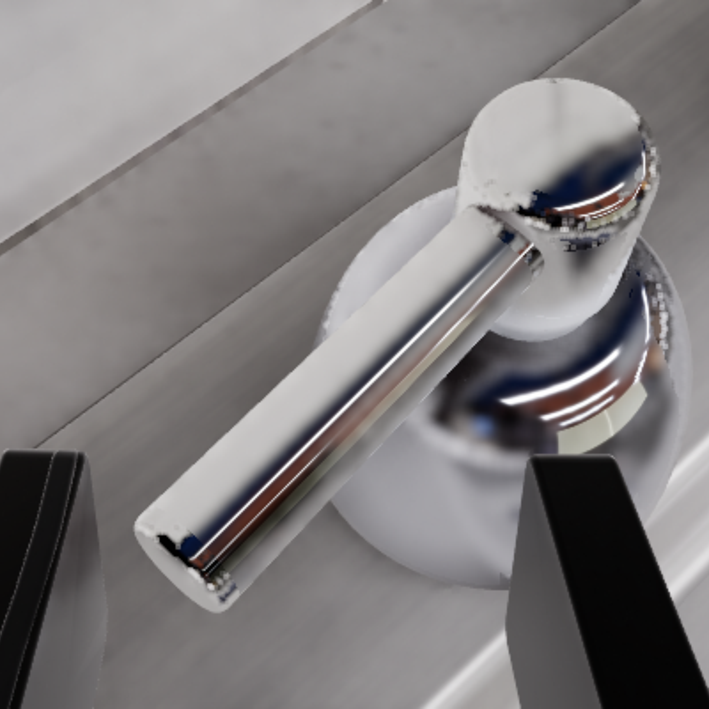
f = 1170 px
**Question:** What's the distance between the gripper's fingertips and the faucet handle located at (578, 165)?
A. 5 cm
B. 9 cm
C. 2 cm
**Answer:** A.

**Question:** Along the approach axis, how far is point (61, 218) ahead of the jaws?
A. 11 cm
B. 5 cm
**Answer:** A.

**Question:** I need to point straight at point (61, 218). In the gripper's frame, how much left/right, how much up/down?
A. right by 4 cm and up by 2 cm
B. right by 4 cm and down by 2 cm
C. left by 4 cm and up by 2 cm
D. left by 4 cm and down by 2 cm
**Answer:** D.

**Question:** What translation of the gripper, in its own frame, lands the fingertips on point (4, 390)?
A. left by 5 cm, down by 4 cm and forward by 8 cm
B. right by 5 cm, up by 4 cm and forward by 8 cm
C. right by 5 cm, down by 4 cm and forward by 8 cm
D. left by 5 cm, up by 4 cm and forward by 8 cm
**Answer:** A.

